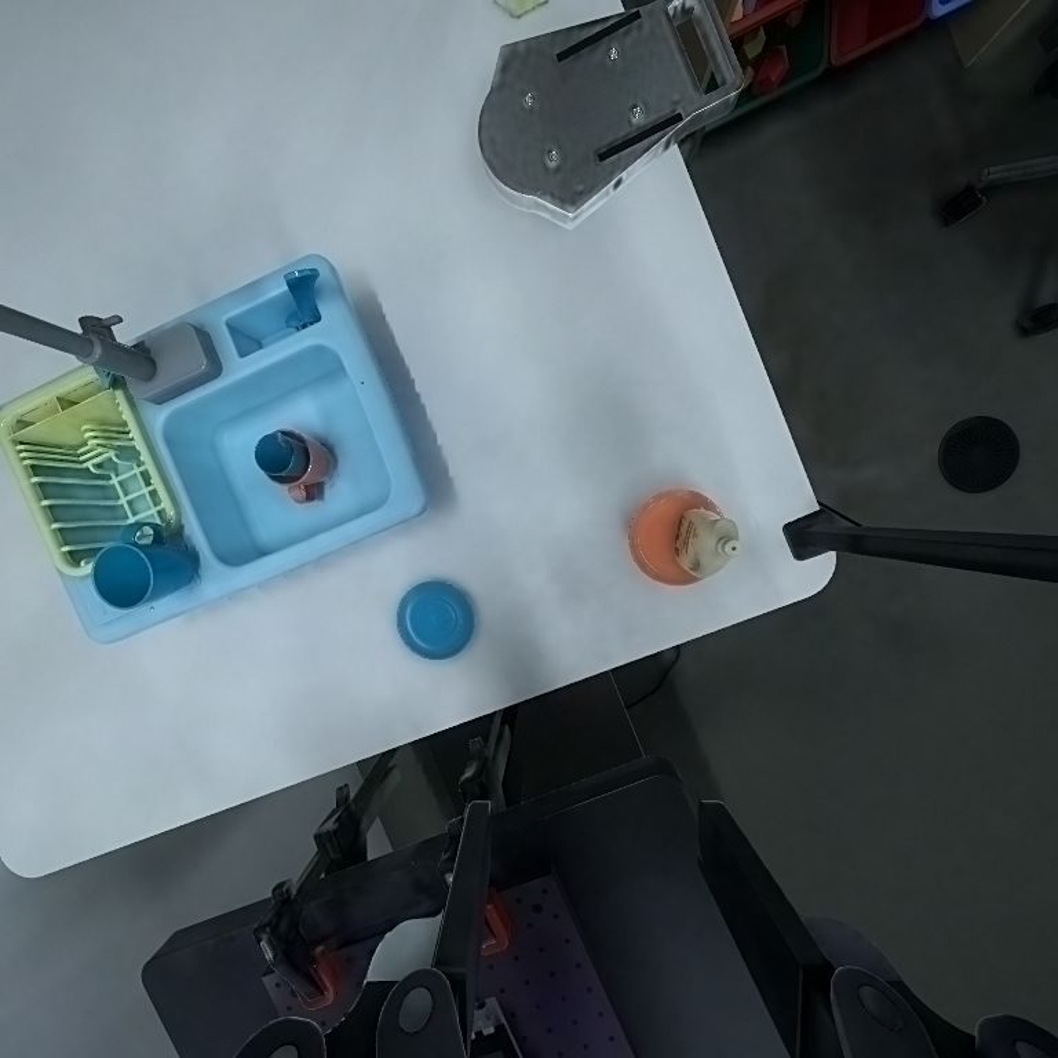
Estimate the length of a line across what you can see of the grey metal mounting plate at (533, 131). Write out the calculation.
True span ≈ 28.5 cm
Edge pixels: (480, 153), (743, 77)
Span in the image = sqrt((743 - 480)^2 + (153 - 77)^2) = 274 px
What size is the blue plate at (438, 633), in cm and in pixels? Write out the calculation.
True span ≈ 9.9 cm
Edge pixels: (396, 620), (475, 620)
Span in the image = 475 - 396 = 79 px
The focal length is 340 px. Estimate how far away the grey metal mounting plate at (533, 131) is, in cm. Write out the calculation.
Depth = focal length * true span / span in the image = 340 * 28.5 / 274 = 35.4 cm
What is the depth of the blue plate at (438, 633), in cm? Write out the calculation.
Depth = focal length * true span / span in the image = 340 * 9.9 / 79 = 42.6 cm
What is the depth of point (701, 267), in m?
0.39
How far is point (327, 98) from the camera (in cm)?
40.6
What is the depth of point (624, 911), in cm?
31.8
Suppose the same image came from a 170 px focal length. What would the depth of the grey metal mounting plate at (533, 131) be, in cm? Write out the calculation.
Depth = focal length * true span / span in the image = 170 * 28.5 / 274 = 17.7 cm
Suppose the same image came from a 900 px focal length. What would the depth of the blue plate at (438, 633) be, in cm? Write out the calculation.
Depth = focal length * true span / span in the image = 900 * 9.9 / 79 = 112.8 cm
